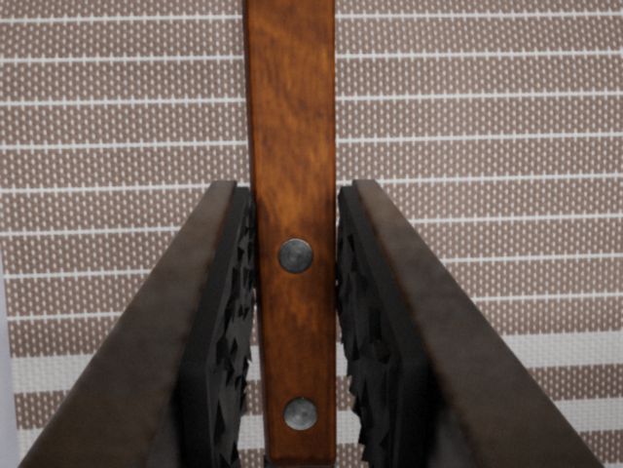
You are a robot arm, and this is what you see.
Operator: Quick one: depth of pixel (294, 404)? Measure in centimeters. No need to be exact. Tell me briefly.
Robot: The distance from the camera to pixel (294, 404) is 9 centimetres.
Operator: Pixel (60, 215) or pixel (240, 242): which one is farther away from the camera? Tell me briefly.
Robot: Depth comparison of pixel (60, 215) and pixel (240, 242): the farther is pixel (60, 215).
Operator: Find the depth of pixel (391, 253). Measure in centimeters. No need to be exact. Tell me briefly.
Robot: Relative to the camera, pixel (391, 253) sits at a depth of 6 centimetres.
